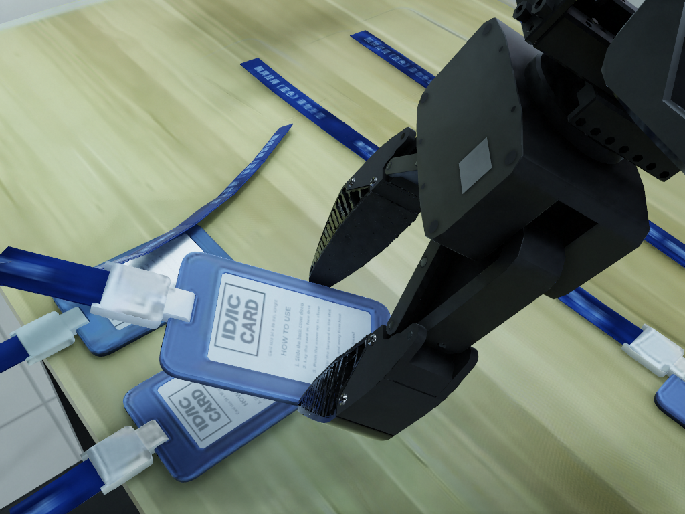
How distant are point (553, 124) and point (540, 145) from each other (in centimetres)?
1.4

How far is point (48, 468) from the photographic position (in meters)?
1.14

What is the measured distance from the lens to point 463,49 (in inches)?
9.85

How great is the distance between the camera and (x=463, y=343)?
0.776ft

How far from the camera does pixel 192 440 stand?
1.242ft

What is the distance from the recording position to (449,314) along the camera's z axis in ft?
0.74

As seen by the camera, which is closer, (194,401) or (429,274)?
(429,274)

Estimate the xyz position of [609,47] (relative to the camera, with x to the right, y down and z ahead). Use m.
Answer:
(0.060, -0.047, 0.155)

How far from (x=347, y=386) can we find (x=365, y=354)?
1.4 centimetres

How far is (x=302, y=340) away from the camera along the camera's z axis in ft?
1.07

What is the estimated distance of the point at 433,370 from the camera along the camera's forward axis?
0.24m

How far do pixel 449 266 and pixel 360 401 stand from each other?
58 mm

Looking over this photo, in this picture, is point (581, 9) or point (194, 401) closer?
point (581, 9)

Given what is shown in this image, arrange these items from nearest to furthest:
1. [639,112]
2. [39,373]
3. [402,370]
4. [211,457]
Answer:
1. [639,112]
2. [402,370]
3. [211,457]
4. [39,373]

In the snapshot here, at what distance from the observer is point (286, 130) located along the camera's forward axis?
0.57 metres

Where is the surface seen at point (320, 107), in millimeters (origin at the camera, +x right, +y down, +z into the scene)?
(-19, -131, 605)

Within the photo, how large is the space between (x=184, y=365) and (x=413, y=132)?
0.14 m
